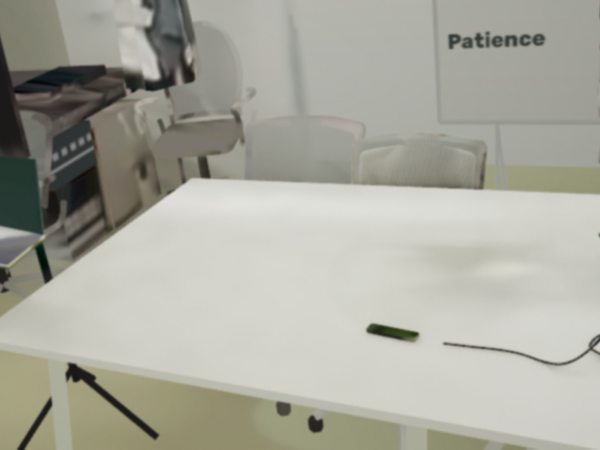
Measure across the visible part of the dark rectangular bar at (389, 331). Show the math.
Real span ≈ 12.8 cm
Edges: (367, 327), (418, 338)
Apparent span = √((418 - 367)² + (338 - 327)²) = 52 px
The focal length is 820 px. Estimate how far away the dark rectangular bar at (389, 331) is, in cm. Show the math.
Depth = focal length × real span / apparent span = 820 × 12.8 / 52 = 201.8 cm
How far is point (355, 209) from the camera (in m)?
2.67
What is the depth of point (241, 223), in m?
2.72
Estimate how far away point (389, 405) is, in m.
1.74
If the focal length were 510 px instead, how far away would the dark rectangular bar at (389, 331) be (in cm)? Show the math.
Depth = focal length × real span / apparent span = 510 × 12.8 / 52 = 125.5 cm
